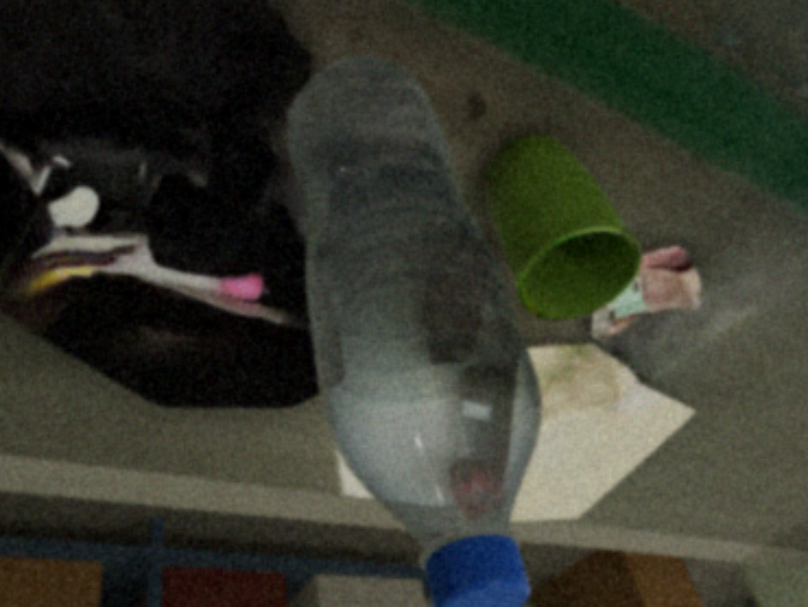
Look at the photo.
What's your best estimate of how long the green cup @ (x=573, y=221) is (centimeters)? Digits only.
Answer: 11.5
distance the thin strip @ (x=236, y=306) and the green cup @ (x=573, y=221)
Give it in centimeters. Digits only.
Answer: 23.6
Okay, the clear water bottle @ (x=416, y=374) versus the thin strip @ (x=236, y=306): which one's closer to the camera?
Answer: clear water bottle
I'm curious how wide the green cup @ (x=573, y=221) is. Give it in centimeters. Digits only.
Answer: 6.4
How much jaw opening does the clear water bottle @ (x=416, y=374) require (centimeters)? Digits only.
Answer: 7.8
Tell me the distance between the camera and the green cup @ (x=573, y=221). Give it in centimeters. Digits only.
Answer: 36.9
